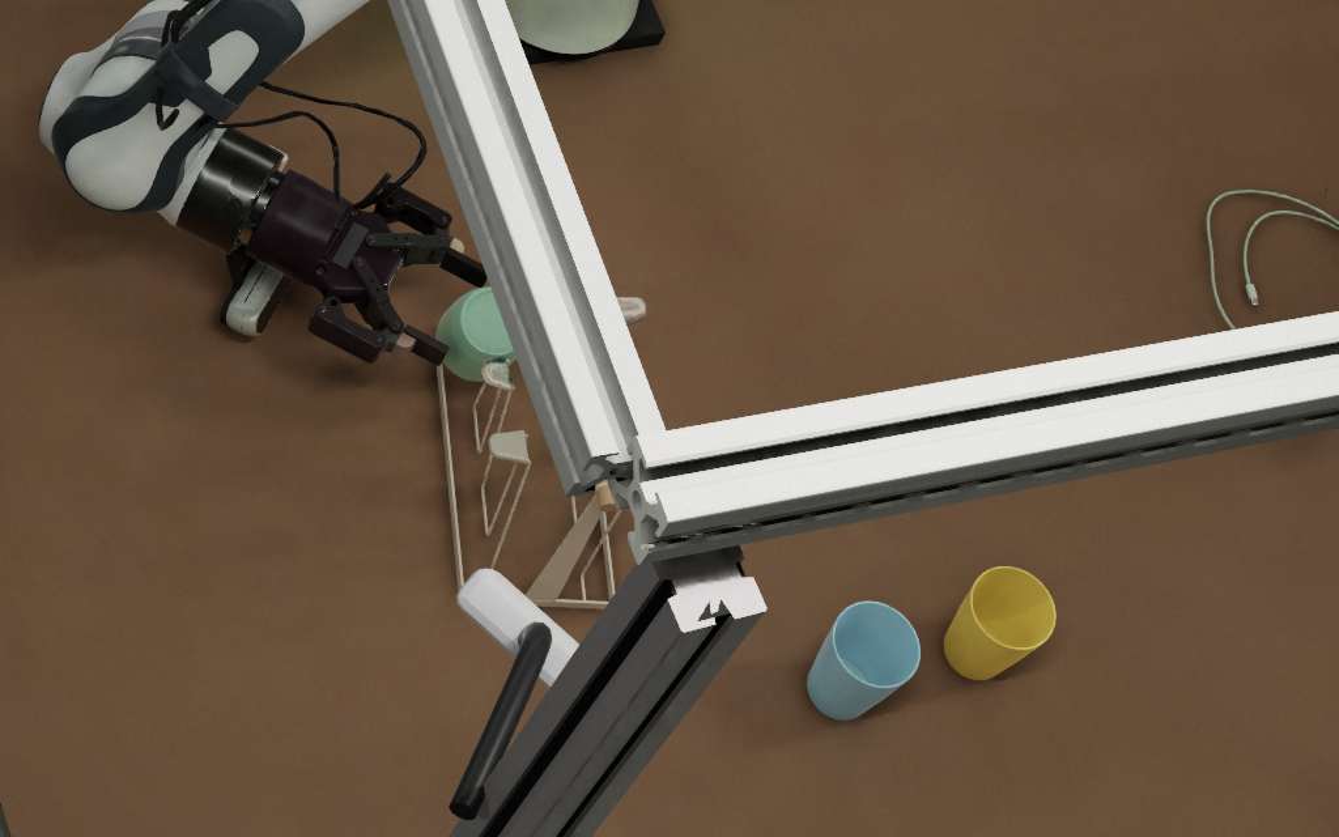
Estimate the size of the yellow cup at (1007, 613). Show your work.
Actual span: about 9.9 cm
Endpoints: (953, 668), (1039, 582)
Span in pixels = sqrt((1039 - 953)^2 + (668 - 582)^2) = 122 px
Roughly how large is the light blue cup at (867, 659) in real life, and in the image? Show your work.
Actual span: about 10.2 cm
Endpoints: (838, 719), (894, 608)
Span in pixels = sqrt((894 - 838)^2 + (719 - 608)^2) = 124 px
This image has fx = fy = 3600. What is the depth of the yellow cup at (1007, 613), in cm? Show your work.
Distance = focal length * actual span / span in pixels = 3600 * 9.9 / 122 = 292.1 cm
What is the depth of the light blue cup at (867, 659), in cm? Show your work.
Distance = focal length * actual span / span in pixels = 3600 * 10.2 / 124 = 296.1 cm
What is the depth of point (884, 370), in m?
3.01
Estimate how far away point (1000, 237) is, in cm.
311.8
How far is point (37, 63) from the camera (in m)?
2.89
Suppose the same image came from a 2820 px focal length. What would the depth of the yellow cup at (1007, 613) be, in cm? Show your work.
Distance = focal length * actual span / span in pixels = 2820 * 9.9 / 122 = 228.8 cm
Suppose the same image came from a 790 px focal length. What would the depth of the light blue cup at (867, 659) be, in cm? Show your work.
Distance = focal length * actual span / span in pixels = 790 * 10.2 / 124 = 65.0 cm
